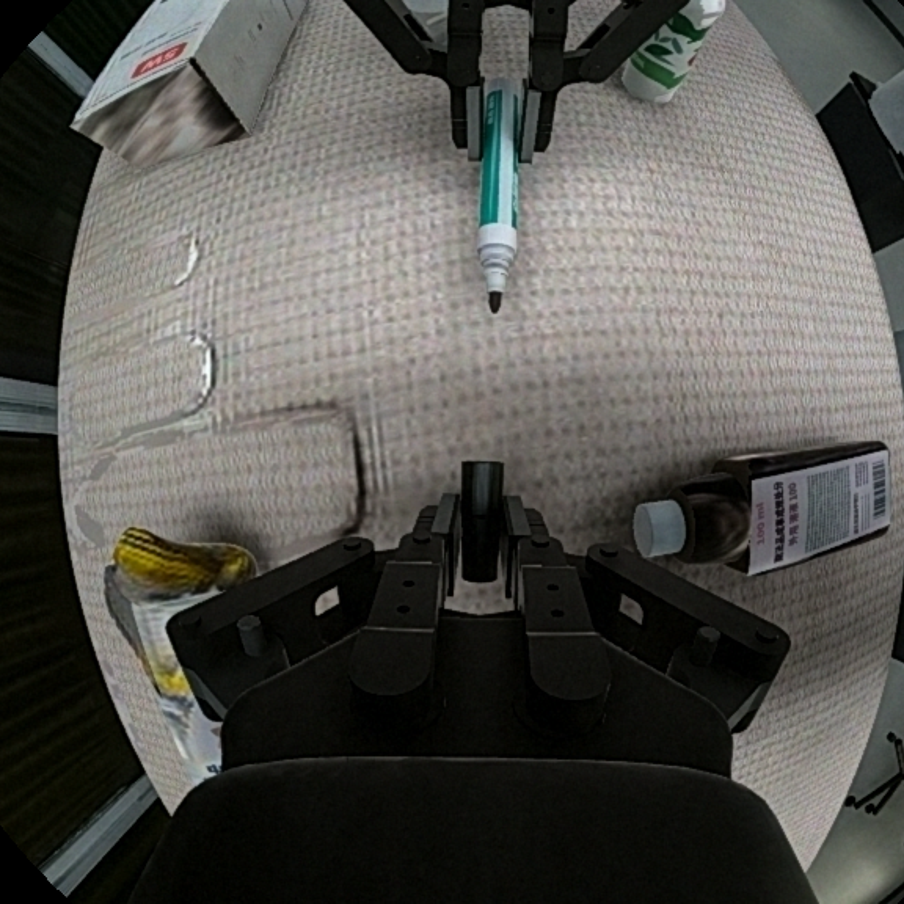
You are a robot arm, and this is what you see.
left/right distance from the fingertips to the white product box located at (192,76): left: 6.1 in
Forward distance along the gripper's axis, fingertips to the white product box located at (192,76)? 1.1 in
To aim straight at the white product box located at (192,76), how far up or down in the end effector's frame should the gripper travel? up: 9.0 in
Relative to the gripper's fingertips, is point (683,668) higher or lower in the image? lower
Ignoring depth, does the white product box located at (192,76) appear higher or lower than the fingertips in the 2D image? higher
